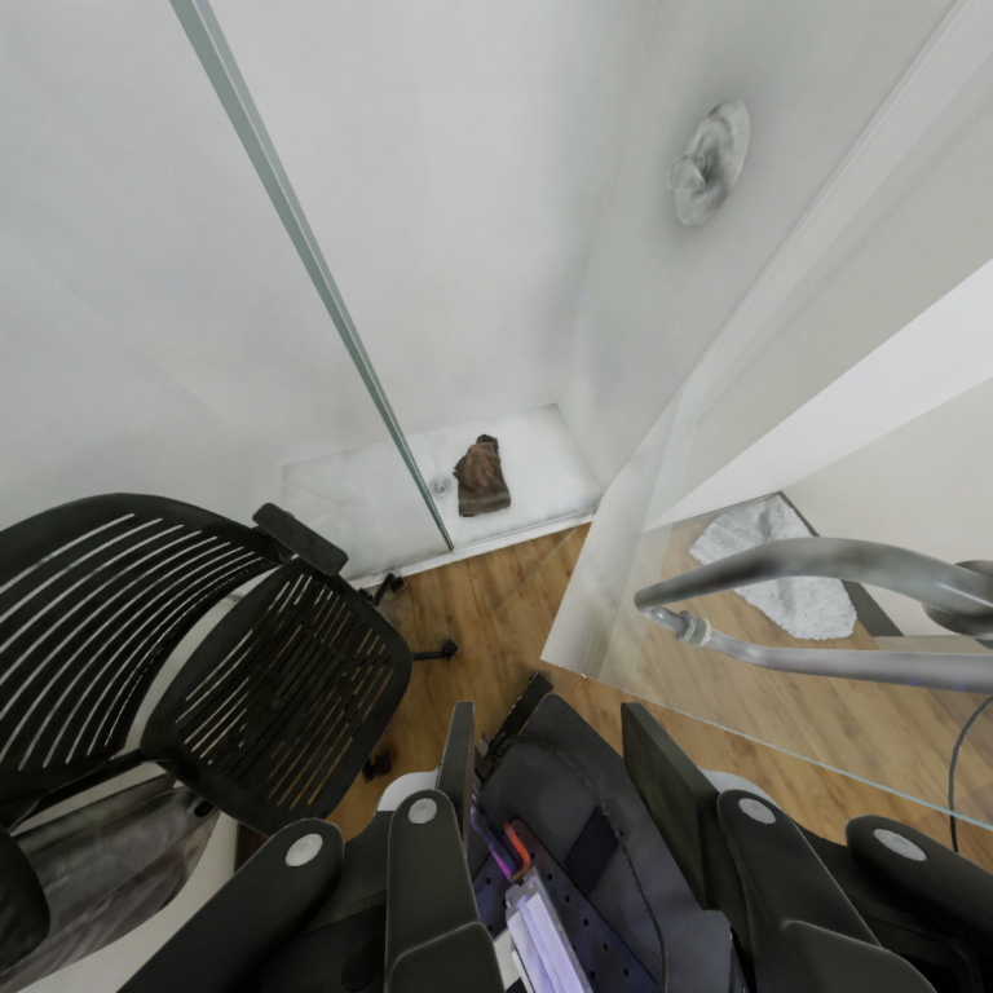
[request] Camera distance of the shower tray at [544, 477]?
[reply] roughly 146 cm
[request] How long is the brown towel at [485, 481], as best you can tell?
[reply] roughly 34 cm
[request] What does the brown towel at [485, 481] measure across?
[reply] roughly 22 cm
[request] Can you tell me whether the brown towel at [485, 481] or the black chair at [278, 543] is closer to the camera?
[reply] the black chair
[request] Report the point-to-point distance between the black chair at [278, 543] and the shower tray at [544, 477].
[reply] roughly 112 cm
